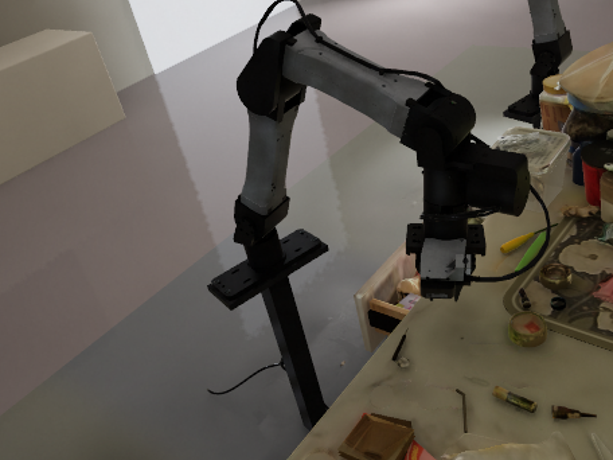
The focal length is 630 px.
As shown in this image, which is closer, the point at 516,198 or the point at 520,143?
the point at 516,198

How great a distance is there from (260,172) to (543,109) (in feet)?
2.078

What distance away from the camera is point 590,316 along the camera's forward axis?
85.9cm

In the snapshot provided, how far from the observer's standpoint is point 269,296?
113.7cm

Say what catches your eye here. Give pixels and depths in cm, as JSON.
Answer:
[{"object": "red tub", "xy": [606, 155], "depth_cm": 102.6}]

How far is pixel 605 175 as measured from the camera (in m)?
0.995

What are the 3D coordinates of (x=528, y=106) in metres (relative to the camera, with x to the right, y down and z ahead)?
(0.510, -0.282, 1.403)

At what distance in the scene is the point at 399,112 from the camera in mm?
723

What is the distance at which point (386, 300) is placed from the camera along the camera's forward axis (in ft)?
4.127

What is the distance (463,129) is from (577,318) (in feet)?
1.128

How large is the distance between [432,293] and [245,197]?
1.230 feet

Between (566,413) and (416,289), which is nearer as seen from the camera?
(566,413)

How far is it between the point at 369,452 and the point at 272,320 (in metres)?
0.491

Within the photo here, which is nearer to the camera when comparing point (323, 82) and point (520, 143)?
point (323, 82)

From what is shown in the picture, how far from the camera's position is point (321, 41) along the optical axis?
769 mm

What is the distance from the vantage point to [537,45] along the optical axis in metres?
1.352

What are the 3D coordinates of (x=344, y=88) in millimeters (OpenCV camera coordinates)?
(47, -173, 761)

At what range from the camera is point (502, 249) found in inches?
39.73
